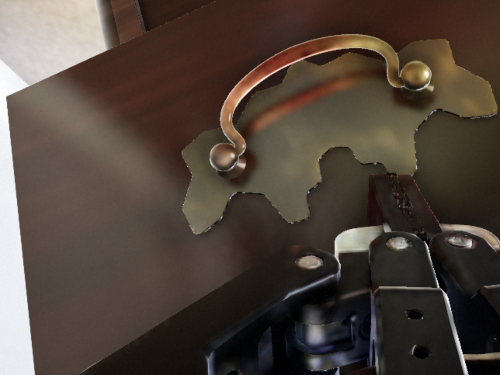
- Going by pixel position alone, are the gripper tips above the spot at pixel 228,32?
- No
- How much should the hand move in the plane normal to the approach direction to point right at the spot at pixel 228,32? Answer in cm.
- 4.7 cm to the left, 3.6 cm up
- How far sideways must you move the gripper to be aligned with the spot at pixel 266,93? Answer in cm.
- 3.3 cm to the left
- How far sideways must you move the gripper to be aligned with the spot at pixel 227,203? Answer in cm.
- 4.5 cm to the left
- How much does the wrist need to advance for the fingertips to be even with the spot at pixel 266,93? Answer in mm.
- ~45 mm
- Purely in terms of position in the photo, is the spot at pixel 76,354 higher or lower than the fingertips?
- Lower
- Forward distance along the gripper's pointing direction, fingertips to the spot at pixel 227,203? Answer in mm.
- ~21 mm
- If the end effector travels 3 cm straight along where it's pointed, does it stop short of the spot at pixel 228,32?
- Yes
